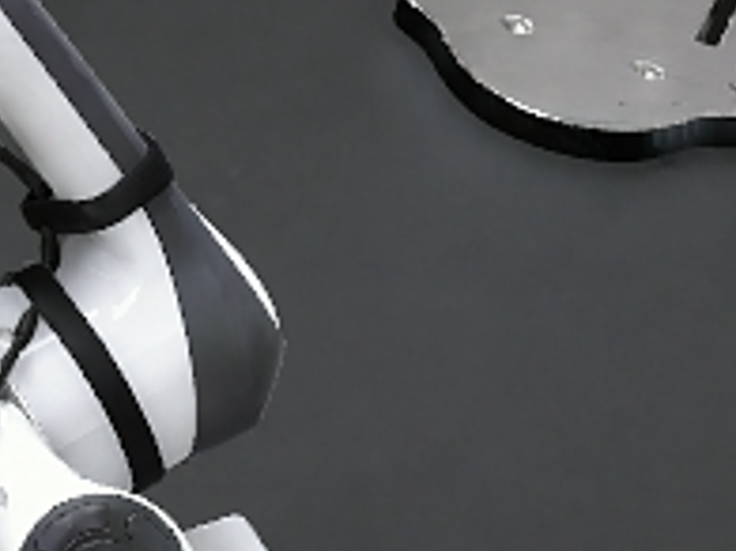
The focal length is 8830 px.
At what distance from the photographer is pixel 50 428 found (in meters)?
3.496

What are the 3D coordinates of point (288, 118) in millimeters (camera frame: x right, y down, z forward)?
(-39, -77, 4368)

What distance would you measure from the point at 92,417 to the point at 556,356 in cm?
77.9

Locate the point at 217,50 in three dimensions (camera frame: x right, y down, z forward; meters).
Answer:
(-0.075, -0.112, 4.402)

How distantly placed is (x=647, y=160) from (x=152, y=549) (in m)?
0.999

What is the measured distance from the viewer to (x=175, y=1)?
4.430 m

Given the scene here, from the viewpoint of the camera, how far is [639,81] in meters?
4.432

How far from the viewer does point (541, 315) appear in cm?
427.9

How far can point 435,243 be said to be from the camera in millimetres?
4308

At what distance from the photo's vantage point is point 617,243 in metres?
4.344

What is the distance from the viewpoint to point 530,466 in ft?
13.698

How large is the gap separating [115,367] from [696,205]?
92.9 centimetres

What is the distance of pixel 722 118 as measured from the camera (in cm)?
442.2

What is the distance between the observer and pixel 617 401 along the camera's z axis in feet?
13.891

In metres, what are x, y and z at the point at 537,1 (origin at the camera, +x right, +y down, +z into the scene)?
(0.086, -0.139, 4.470)
